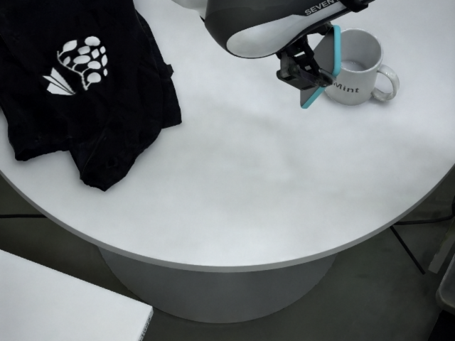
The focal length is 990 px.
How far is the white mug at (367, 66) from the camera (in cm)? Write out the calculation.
Physical size ≈ 11.4 cm
Endpoints: (357, 105), (376, 37)
Size in the image = √((376 − 357)² + (105 − 37)²) = 71 px
Distance from the camera = focal length × physical size ÷ size in the image = 990 × 11.4 ÷ 71 = 159.0 cm
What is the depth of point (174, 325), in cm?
218.3
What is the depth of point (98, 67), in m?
1.550
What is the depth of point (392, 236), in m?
2.291
